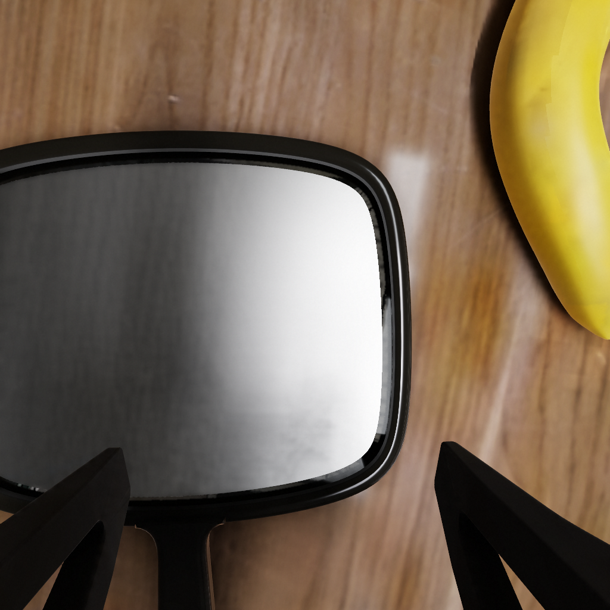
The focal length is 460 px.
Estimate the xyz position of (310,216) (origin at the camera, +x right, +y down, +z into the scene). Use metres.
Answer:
(0.002, -0.035, 0.180)

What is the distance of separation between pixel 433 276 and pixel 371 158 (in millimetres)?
54

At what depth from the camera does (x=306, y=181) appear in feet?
0.589

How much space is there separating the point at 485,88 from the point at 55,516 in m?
0.199

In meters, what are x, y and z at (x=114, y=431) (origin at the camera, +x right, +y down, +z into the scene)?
(-0.076, 0.050, 0.182)

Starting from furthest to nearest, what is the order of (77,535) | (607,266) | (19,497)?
1. (19,497)
2. (607,266)
3. (77,535)

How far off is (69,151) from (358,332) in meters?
0.129

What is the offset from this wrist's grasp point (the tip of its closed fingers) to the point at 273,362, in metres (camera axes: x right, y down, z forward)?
(-0.008, -0.014, 0.078)

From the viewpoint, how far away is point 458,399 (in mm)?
192

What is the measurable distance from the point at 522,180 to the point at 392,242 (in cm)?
5.0

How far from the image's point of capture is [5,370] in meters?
0.179

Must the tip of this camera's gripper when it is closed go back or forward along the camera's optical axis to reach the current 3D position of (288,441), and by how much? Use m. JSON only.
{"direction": "forward", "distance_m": 0.080}

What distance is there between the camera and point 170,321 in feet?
0.592

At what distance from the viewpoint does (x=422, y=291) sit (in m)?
0.189

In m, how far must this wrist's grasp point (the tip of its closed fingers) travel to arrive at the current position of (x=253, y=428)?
0.082

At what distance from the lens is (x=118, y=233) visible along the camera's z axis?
178 millimetres

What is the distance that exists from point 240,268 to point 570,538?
5.49 inches

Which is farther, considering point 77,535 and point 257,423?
point 257,423

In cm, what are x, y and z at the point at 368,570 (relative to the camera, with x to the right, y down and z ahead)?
(2.7, 11.3, 19.5)

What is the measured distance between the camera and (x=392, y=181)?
18.6 centimetres

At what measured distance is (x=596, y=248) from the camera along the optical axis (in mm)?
158

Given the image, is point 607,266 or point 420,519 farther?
point 420,519

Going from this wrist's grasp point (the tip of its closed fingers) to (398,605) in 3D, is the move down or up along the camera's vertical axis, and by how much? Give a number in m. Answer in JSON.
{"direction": "down", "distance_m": 0.092}

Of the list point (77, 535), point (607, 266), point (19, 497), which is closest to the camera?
point (77, 535)

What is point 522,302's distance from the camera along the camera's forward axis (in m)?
0.190
